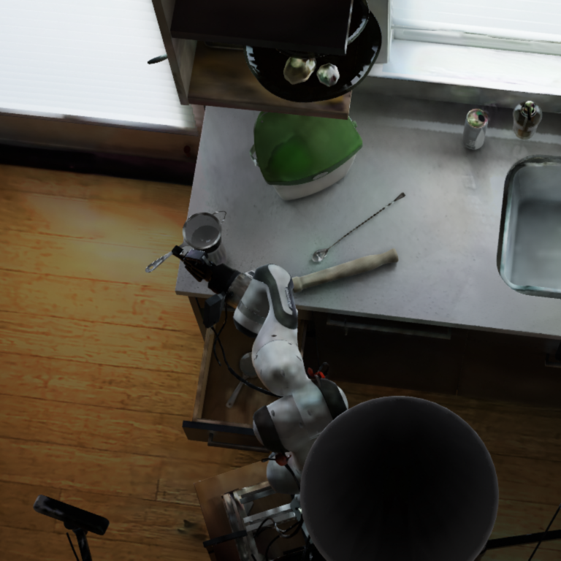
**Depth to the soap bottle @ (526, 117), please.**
436cm

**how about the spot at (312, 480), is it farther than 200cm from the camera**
Yes

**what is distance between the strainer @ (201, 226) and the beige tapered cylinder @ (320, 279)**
35cm

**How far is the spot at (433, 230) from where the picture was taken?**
443cm

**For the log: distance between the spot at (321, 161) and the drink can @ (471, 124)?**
41cm

